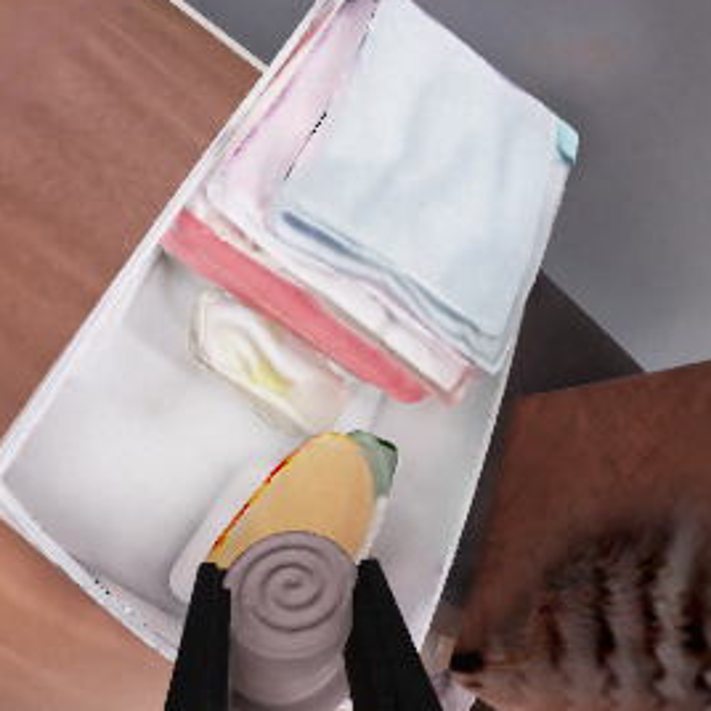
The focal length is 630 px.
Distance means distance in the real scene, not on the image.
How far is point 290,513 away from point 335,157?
17.2 cm

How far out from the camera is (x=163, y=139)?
0.390 metres

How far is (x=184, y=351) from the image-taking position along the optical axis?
1.190 ft

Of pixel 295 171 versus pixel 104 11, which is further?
pixel 104 11

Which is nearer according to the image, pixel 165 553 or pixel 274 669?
pixel 274 669

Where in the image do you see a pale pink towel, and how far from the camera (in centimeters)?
(242,192), 27.3 centimeters

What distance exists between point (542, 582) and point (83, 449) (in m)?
0.244

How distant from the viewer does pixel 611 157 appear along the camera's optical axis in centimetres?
55.9

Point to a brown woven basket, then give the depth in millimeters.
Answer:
(683,468), 287 millimeters

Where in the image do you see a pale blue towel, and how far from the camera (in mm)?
(468, 240), 327 mm

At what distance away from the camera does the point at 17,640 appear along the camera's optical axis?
0.908 feet

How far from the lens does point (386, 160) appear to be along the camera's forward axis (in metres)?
0.304

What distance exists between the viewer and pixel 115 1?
15.29 inches

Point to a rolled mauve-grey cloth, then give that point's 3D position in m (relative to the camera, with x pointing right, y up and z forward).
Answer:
[266,587], at (-0.016, -0.048, 0.125)

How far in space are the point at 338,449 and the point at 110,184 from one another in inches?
8.33

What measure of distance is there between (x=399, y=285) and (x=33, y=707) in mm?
289

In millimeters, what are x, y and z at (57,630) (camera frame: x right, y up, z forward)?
(-143, -154, 291)

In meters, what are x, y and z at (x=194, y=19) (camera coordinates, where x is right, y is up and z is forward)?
(-0.122, 0.258, 0.429)

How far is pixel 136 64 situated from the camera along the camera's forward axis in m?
0.389

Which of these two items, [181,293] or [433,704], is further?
[181,293]

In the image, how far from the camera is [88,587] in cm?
20.5
